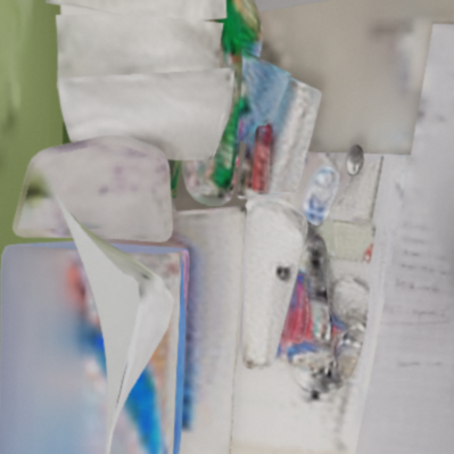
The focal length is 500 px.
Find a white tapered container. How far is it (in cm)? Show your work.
Position in the image: (280, 242)
Endpoints: (270, 365), (277, 198)
Size in the image = sqrt((277 - 270)^2 + (365 - 198)^2) = 167 px
Physical size ≈ 11.6 cm
Depth = focal length * physical size / size in the image = 500 * 11.6 / 167 = 34.7 cm
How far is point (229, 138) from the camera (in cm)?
34.0
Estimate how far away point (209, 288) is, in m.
0.344
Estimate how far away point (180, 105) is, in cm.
27.8
